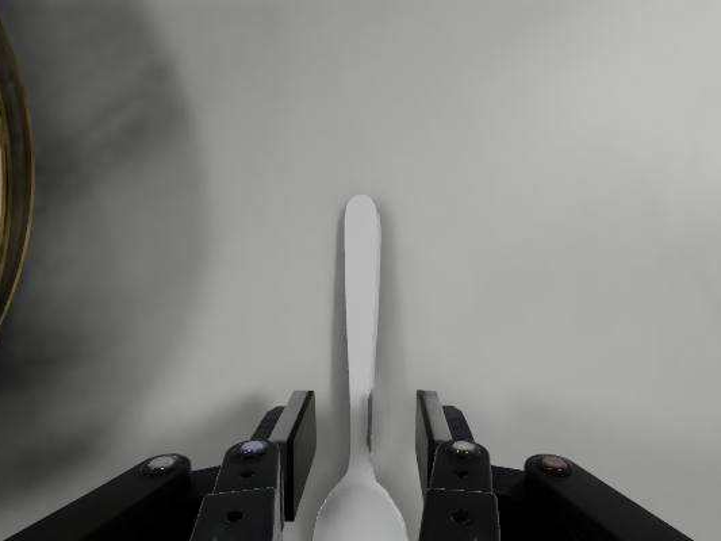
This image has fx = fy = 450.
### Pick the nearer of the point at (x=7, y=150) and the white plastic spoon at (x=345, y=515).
The point at (x=7, y=150).

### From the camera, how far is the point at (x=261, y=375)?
0.177 metres.

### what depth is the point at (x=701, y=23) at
0.154 metres.

